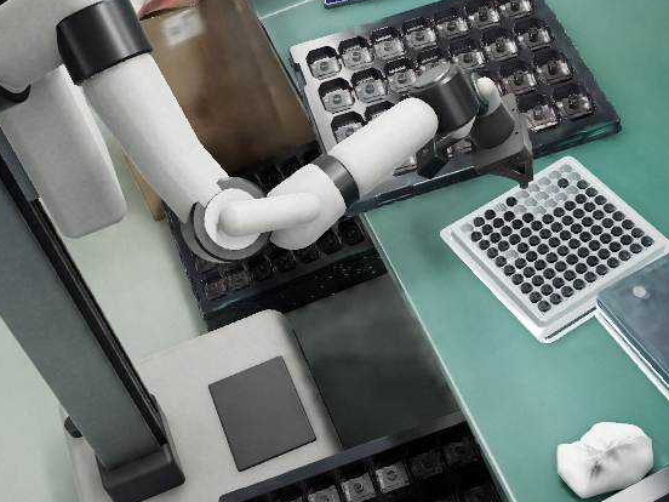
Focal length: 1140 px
Distance of the white crumpled cloth at (632, 454) from the lens in metres? A rough figure will do. Tell me briefly.

Looks like 1.3 metres.

From the camera, how far is the white tray at (461, 230) in metres? A rough figure will do. Tell me briefly.

Roughly 1.5 metres from the viewpoint.

At what distance from the camera does the surface at (186, 494) appear in metres? A rough figure will do. Tell me briefly.

Approximately 2.0 metres.

Range to the surface at (339, 372) in metres? A rough figure will do. Tell me briefly.

Maybe 2.3 metres.

